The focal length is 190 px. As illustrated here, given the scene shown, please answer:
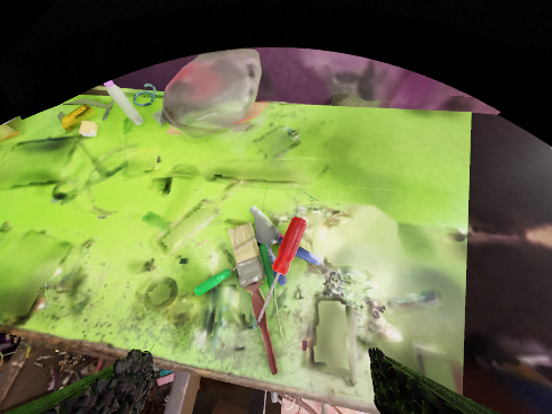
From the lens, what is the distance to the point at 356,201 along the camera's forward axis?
44.0cm

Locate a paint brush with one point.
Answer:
[251, 258]

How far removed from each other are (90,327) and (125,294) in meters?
0.070

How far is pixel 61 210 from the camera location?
42.3cm

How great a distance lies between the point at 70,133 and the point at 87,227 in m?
0.337

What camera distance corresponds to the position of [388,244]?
39.6cm

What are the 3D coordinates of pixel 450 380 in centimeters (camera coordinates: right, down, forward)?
(27.8, 27.7, 30.1)

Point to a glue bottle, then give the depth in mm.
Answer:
[113, 90], 455 mm

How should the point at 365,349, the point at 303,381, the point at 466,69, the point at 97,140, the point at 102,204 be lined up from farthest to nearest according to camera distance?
1. the point at 97,140
2. the point at 102,204
3. the point at 365,349
4. the point at 303,381
5. the point at 466,69

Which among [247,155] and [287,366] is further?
[247,155]

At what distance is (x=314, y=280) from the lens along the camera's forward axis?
0.363m

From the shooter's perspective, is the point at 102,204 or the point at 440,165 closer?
the point at 102,204

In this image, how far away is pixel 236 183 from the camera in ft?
1.506

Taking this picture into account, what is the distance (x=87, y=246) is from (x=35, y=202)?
0.666 feet

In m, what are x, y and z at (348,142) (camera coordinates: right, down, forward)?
(0.198, -0.175, 0.518)

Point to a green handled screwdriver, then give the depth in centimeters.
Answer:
(212, 280), 34.3 centimeters

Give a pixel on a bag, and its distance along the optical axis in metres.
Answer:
(199, 107), 0.457 metres

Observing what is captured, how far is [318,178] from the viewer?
466 millimetres

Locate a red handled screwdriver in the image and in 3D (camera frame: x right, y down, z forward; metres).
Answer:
[297,234], at (0.039, 0.050, 0.338)

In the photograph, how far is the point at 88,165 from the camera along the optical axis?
1.576ft

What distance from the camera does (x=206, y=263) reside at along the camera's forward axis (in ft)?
1.230
